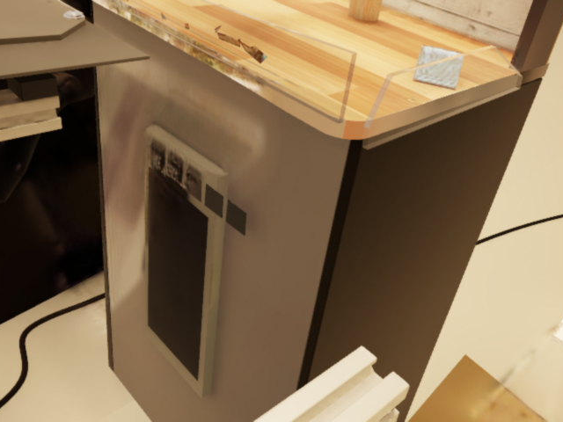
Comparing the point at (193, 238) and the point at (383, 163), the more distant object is the point at (193, 238).
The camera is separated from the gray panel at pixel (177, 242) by 50.4 centimetres.
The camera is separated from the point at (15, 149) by 71.3 centimetres.
